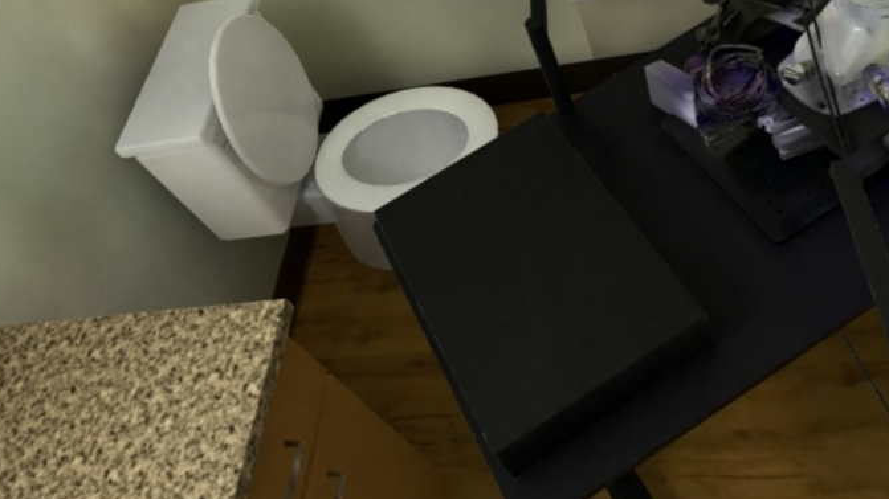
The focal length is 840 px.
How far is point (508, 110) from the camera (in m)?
2.567
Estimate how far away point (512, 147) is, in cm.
135.0
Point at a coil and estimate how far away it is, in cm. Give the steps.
Location: (718, 65)
Edges: (697, 94), (773, 71)
Apparent span = sqrt((773 - 697)^2 + (94 - 71)^2) = 79 px
Real span ≈ 12.2 cm
Distance = focal length * real span / apparent span = 840 * 12.2 / 79 = 129.7 cm
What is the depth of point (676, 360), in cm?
111.4
